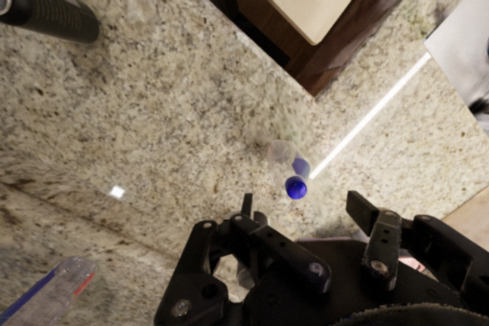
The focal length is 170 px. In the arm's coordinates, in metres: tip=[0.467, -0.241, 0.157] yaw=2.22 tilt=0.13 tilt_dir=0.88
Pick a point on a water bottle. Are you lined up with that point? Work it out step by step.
Water bottle: pixel (63, 286)
Where the gripper would land: (273, 136)
Error right in the picture ≈ -0.377 m
Error up in the picture ≈ -0.214 m
Picture right, in the arm's axes = (cos(yaw), sin(yaw)) = (cos(2.22), sin(2.22)) = (-0.605, 0.797)
Picture up, in the arm's axes = (-sin(yaw), cos(yaw)) = (-0.797, -0.605)
Move = error right * picture right + error up * picture up = -0.377 * (-0.605, 0.797) + (-0.214) * (-0.797, -0.605) = (0.399, -0.171) m
New position = tip + move = (0.467, -0.241) + (0.399, -0.171) = (0.866, -0.412) m
Length of the move = sqrt(0.399^2 + (-0.171)^2) = 0.434 m
Lined up (within 0.02 m)? 0.434 >= 0.02, so no
